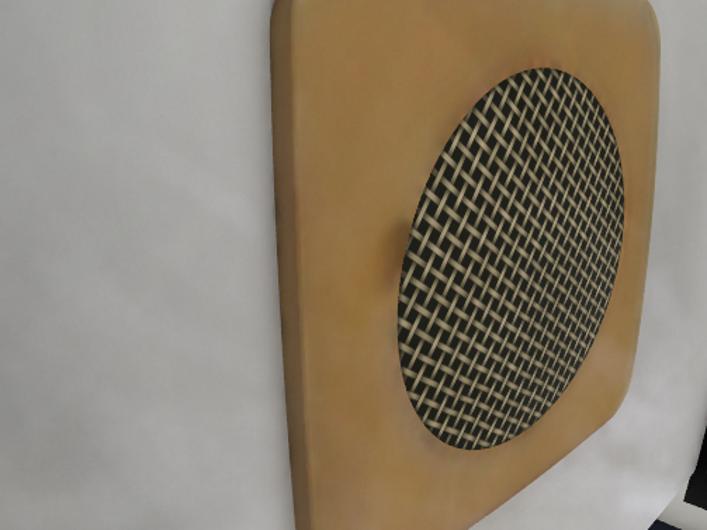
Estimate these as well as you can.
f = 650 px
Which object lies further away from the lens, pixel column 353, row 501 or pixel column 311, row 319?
pixel column 353, row 501

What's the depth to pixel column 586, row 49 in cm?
16.0

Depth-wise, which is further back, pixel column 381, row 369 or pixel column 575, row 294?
pixel column 575, row 294

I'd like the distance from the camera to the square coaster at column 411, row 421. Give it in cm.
14.4

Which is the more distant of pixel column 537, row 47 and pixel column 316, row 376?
pixel column 537, row 47

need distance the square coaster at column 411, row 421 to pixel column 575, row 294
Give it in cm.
6.9

